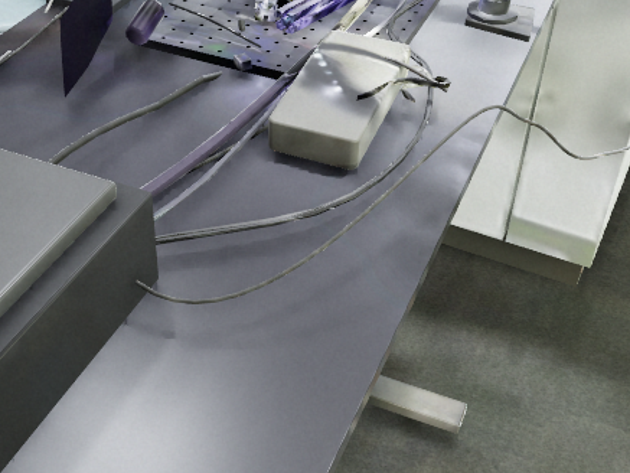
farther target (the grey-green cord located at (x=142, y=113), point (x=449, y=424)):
point (x=449, y=424)
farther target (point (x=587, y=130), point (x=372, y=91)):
point (x=587, y=130)
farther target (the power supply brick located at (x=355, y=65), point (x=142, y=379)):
power supply brick located at (x=355, y=65)
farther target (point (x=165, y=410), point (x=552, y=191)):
point (x=552, y=191)
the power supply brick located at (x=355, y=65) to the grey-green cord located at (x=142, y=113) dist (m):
0.235
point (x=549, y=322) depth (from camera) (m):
2.172
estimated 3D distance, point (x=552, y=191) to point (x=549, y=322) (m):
0.313
